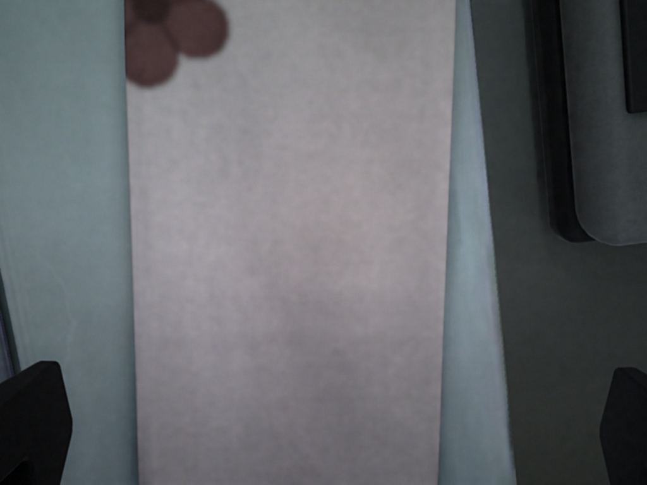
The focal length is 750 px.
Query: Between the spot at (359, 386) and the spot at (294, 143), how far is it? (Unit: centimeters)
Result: 5.4 centimeters
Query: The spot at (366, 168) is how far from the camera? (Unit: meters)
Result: 0.153 meters
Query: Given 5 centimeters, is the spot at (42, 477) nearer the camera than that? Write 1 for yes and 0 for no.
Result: 0
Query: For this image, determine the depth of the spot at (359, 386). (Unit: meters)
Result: 0.161 meters
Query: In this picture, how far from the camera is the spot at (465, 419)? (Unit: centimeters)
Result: 16.7 centimeters
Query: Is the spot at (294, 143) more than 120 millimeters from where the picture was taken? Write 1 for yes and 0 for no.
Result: 1
